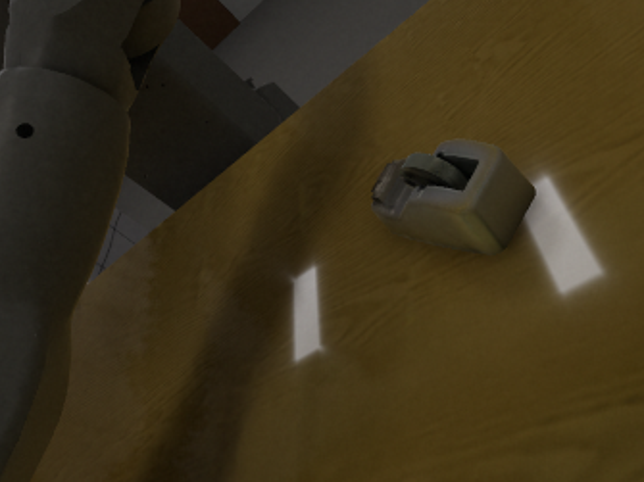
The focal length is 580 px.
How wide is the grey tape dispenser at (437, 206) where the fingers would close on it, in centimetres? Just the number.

8

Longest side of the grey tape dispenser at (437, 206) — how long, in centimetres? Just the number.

11

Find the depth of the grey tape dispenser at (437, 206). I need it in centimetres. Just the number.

36

